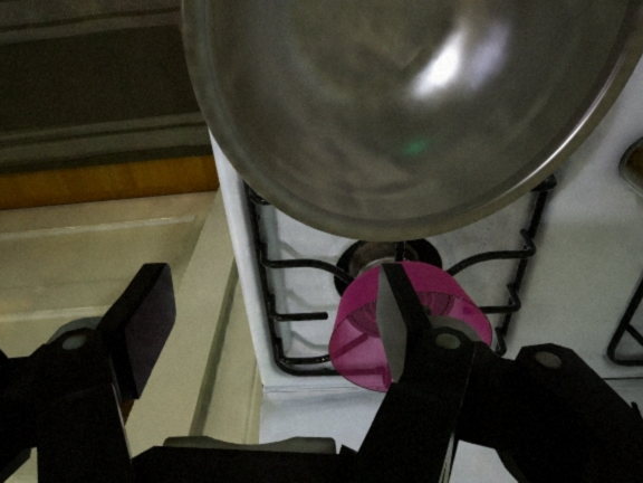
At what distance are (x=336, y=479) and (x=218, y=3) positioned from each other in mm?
173

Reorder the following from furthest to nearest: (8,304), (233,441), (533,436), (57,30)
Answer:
(57,30) → (8,304) → (233,441) → (533,436)

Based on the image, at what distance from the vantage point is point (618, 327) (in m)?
0.420

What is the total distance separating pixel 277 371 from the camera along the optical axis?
45.1 cm

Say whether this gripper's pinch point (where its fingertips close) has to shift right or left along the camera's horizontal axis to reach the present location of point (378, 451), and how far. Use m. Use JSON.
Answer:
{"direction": "right", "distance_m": 0.024}

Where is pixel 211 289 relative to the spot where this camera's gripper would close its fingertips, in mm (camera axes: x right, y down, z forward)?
(-178, 70, 593)

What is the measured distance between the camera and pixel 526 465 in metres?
0.092

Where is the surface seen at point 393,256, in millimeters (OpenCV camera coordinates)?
(64, 14, 386)

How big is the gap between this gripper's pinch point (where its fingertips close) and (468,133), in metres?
0.151

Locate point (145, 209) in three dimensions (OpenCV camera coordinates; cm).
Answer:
(-54.0, -9.7, 128.0)

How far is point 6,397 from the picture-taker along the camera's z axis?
0.270 feet

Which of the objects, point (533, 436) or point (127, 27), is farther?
point (127, 27)

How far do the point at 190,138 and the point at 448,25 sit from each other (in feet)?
3.656

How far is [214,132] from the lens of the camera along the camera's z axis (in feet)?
0.523

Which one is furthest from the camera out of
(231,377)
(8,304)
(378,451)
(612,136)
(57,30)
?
(57,30)

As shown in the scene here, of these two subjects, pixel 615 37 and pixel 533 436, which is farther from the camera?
pixel 615 37

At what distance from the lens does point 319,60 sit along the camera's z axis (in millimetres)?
239

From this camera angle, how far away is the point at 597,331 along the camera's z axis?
0.421 metres

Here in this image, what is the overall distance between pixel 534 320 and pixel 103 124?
1.227m

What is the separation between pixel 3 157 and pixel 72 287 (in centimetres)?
59.1

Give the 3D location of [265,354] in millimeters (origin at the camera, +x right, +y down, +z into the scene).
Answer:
(-58, 116, 433)

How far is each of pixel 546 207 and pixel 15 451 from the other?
357mm

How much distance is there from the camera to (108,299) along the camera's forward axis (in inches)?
37.05

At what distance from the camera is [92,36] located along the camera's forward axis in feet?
3.539

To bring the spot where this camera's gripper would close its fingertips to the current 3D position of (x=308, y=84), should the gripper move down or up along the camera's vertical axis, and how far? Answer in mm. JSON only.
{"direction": "up", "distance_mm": 102}

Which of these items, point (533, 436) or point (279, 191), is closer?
point (533, 436)

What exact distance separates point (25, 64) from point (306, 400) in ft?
3.969
